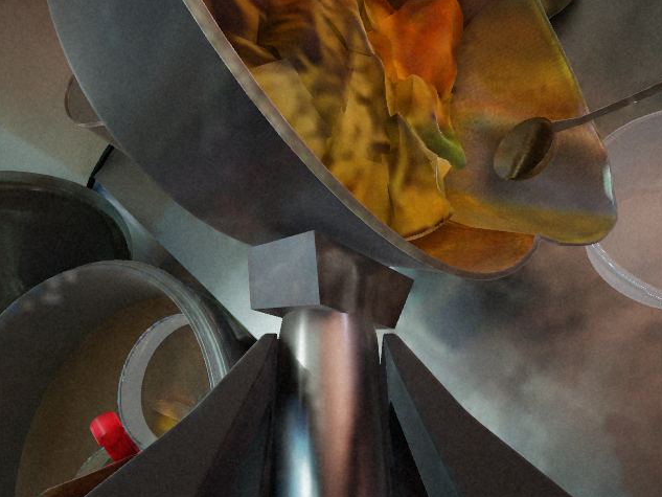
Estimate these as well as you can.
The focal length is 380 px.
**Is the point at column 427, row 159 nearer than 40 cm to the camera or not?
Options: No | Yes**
Yes

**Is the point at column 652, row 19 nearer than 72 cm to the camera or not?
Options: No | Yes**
Yes

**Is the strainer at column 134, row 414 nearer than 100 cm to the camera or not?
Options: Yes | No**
Yes

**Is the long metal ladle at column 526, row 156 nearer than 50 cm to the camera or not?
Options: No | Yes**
Yes

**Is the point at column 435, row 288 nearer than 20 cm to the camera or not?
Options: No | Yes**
No

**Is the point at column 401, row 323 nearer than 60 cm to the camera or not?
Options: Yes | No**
Yes

